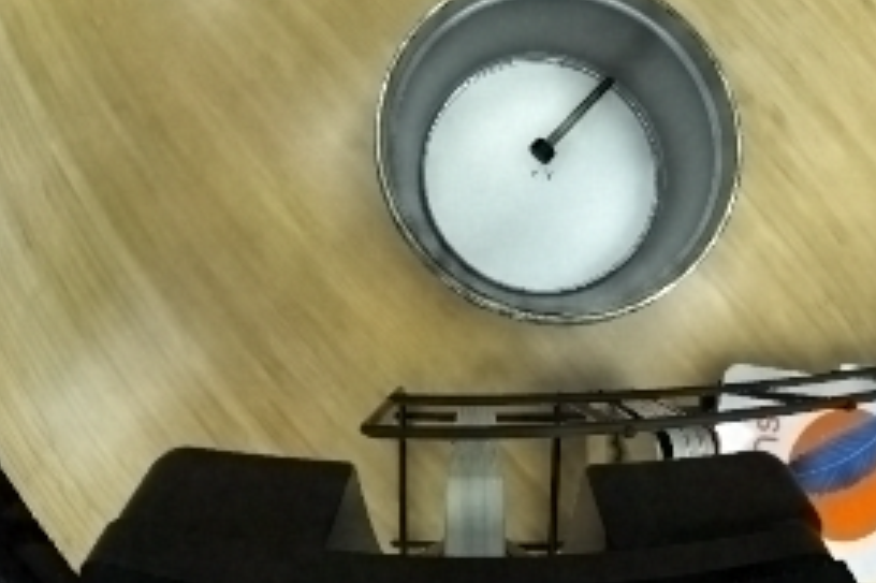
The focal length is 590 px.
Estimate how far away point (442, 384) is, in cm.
24.3
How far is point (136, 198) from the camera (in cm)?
25.1
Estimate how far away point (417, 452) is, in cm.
23.9
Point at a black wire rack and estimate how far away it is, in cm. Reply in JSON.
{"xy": [558, 430], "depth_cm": 13.5}
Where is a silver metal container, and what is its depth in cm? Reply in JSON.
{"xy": [549, 265], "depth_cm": 22.5}
